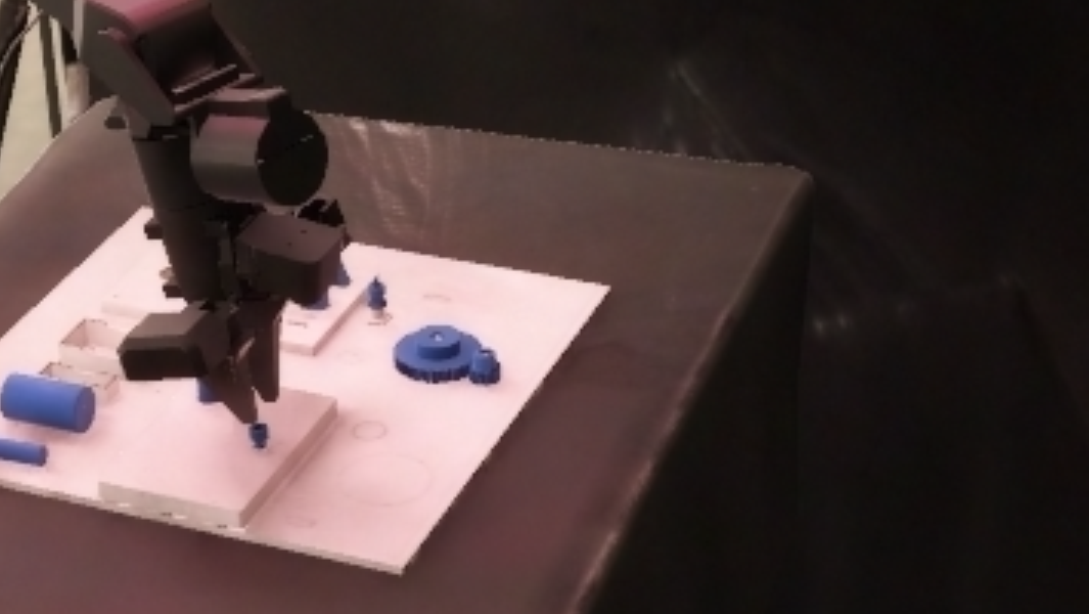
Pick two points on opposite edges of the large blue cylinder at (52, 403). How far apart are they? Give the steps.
Real size ≈ 6.5 cm
Opposite edges: (0, 394), (94, 411)
Apparent size = √((94 - 0)² + (411 - 394)²) = 96 px
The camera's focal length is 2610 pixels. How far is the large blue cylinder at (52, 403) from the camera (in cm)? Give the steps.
Depth = focal length · real size / apparent size = 2610 · 6.5 / 96 = 176.7 cm
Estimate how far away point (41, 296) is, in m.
1.94
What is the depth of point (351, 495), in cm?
168.4
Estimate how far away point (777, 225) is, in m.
1.96
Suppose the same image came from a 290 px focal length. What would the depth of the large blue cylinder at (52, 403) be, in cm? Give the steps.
Depth = focal length · real size / apparent size = 290 · 6.5 / 96 = 19.6 cm
